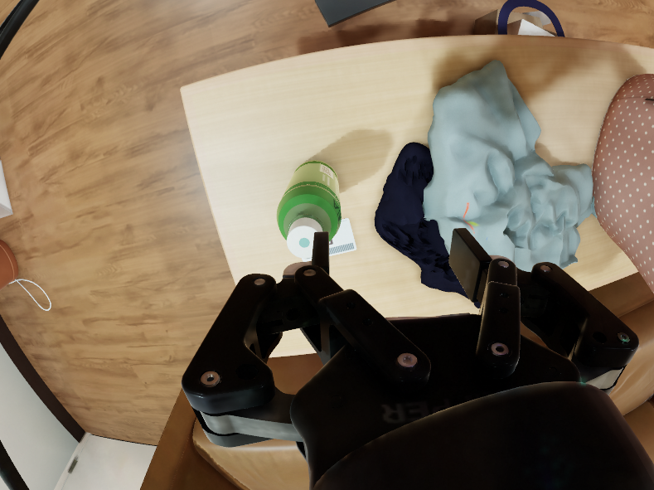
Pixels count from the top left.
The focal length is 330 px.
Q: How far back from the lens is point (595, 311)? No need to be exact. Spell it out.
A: Nine centimetres
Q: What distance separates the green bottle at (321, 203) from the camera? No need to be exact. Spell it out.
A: Thirty-one centimetres
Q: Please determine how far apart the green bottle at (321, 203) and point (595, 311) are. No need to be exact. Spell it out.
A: Twenty-five centimetres
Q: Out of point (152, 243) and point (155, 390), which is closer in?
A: Point (152, 243)
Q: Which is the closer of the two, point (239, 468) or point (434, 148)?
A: Point (434, 148)
